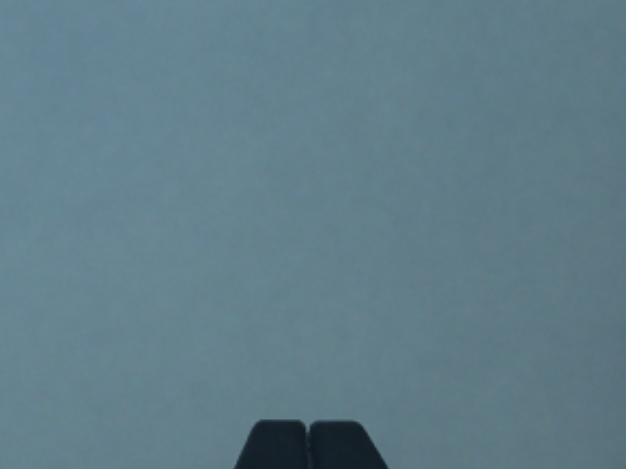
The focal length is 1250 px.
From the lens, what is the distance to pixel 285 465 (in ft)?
0.31

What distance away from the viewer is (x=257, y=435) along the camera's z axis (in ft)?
0.32

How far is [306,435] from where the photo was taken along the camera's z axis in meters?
0.10

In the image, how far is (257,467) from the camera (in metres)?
0.09

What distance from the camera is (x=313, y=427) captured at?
0.321 ft

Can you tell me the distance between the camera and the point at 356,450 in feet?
0.31

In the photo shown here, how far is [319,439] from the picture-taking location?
96mm

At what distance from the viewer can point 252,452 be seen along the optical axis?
9.4cm

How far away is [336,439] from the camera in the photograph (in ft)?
0.32
